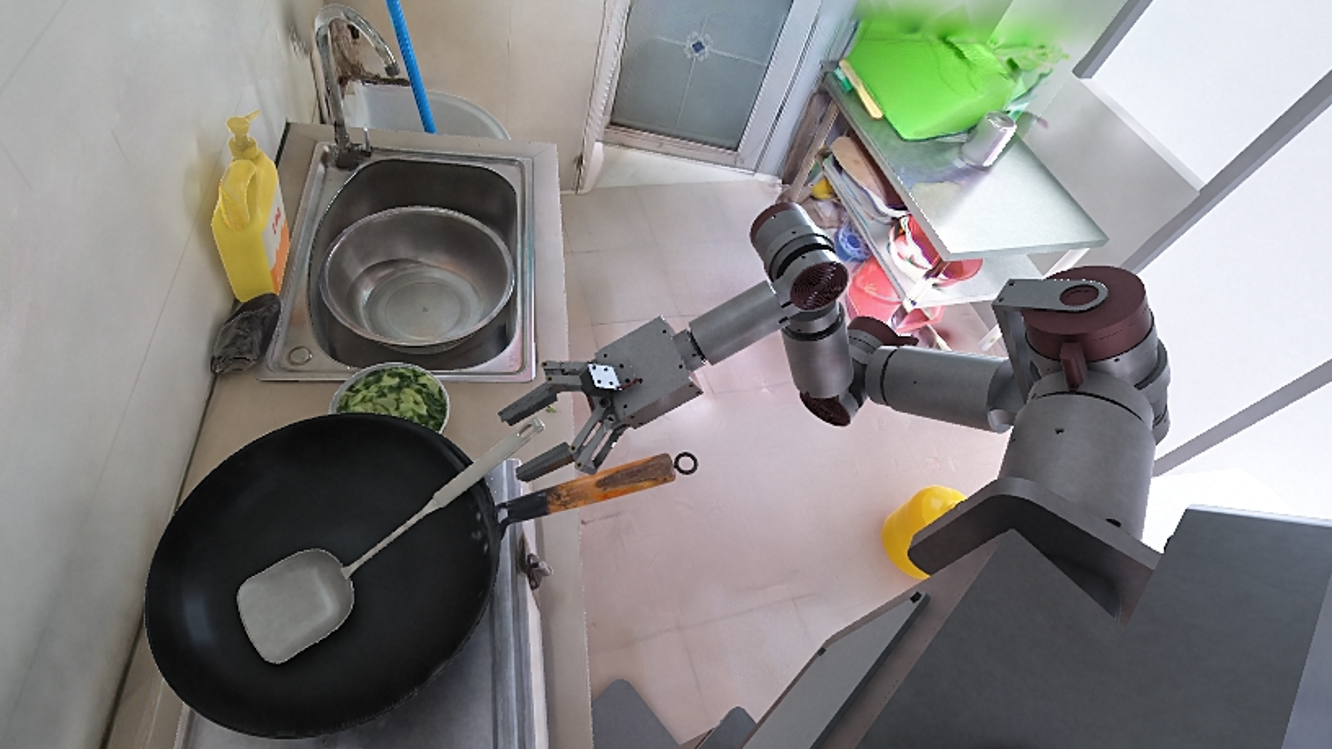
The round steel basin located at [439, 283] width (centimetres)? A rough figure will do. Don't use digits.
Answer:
thirty-four centimetres
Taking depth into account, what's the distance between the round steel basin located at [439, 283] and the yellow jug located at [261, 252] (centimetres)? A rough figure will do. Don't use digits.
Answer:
forty-one centimetres
